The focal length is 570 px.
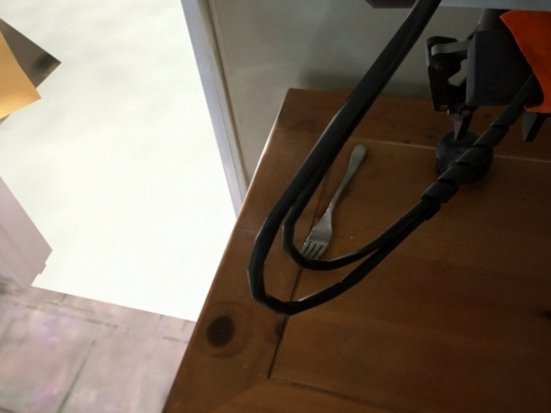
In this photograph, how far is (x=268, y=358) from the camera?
51.3 centimetres

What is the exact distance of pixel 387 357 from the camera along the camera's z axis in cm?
50.2

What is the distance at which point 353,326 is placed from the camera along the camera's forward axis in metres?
0.525

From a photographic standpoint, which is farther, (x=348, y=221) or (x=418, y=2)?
(x=348, y=221)

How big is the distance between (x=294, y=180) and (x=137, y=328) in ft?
4.681

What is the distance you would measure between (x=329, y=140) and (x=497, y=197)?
1.499 feet

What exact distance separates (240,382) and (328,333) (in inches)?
3.60

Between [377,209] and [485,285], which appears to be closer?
[485,285]

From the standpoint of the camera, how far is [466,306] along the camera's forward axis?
0.526 metres

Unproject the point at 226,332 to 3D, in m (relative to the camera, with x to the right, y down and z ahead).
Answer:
(-0.046, 0.119, 0.534)

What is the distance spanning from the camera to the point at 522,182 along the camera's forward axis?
2.002 ft

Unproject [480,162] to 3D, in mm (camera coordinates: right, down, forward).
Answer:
(110, -23, 308)

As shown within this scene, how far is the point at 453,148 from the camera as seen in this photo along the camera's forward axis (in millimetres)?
585

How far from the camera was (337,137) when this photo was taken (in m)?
0.197

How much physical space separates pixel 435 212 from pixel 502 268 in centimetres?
26.9

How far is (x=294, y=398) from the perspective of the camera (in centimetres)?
48.7

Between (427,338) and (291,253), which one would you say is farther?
(427,338)
